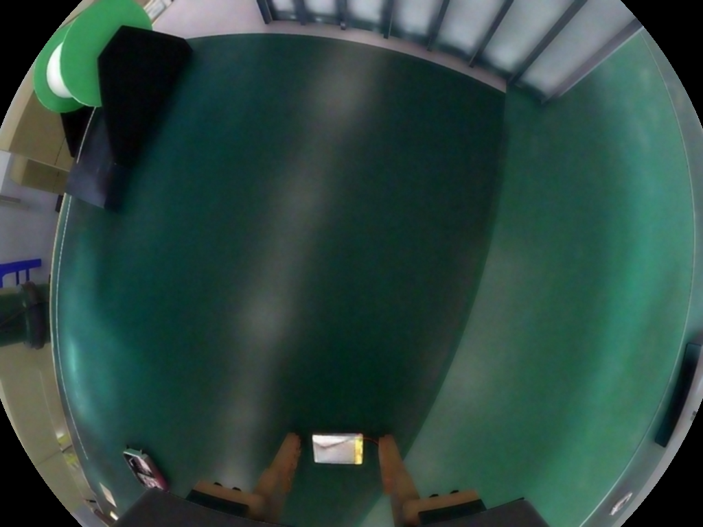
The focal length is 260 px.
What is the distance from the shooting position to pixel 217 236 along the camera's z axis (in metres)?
0.121

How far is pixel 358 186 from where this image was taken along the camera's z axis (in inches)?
4.76

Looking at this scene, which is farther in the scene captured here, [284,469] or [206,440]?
[206,440]

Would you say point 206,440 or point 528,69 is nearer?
point 528,69

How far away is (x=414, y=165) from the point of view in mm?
121

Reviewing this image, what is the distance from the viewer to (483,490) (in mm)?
120

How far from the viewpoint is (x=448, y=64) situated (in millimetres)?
120

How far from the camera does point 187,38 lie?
12.2 centimetres

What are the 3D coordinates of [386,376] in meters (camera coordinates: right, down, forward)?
(0.018, 0.056, 0.121)

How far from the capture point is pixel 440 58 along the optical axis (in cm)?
12.1

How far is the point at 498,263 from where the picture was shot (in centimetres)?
12.1

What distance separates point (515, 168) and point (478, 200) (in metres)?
0.035

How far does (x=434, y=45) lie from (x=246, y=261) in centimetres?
17.1

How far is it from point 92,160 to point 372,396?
0.242 meters

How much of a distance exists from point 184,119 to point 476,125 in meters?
0.176

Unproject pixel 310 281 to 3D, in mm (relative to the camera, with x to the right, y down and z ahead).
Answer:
(-19, 9, 121)
